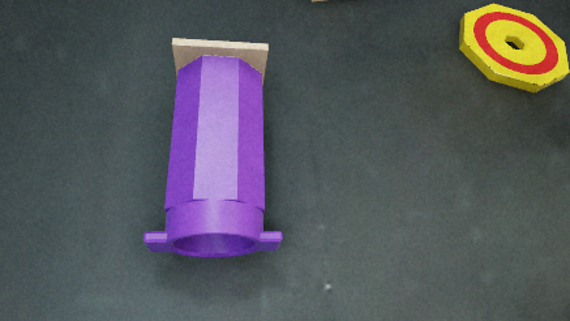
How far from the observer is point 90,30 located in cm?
19.8

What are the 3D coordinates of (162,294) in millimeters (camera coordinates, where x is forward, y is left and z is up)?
(144, 41, -45)

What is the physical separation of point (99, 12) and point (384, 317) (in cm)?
18.9

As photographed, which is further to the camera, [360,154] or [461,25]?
[461,25]

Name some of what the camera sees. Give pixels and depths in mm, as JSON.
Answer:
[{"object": "yellow octagonal disc", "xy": [519, 68], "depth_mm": 216}, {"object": "housing", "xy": [217, 218], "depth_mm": 126}]

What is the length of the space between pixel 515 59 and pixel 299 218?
0.15 m

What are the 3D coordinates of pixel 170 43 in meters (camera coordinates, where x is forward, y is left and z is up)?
(0.201, 0.056, 0.057)

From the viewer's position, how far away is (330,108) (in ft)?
0.64

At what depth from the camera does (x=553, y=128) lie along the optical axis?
0.21 m

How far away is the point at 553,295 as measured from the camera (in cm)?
16.3

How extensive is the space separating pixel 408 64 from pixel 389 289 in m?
0.12

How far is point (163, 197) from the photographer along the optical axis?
0.529 ft

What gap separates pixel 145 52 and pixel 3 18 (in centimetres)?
6.9

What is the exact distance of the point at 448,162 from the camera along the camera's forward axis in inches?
7.38

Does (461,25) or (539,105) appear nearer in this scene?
(539,105)

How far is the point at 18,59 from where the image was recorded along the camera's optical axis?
0.18m

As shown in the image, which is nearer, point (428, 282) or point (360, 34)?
point (428, 282)

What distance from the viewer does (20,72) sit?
0.18 m
